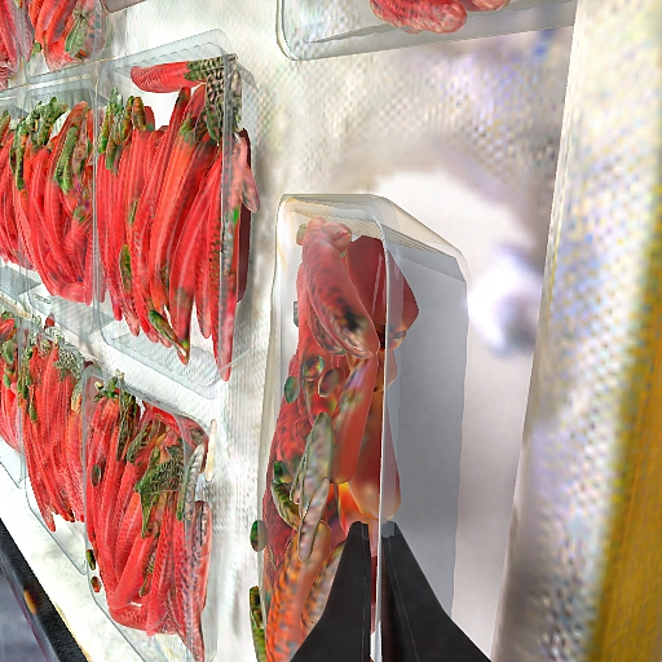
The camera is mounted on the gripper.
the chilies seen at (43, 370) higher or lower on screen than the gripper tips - Higher
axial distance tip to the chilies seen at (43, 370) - 0.290 m
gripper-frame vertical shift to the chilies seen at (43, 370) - Down 0.051 m
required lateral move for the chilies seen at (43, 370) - Left
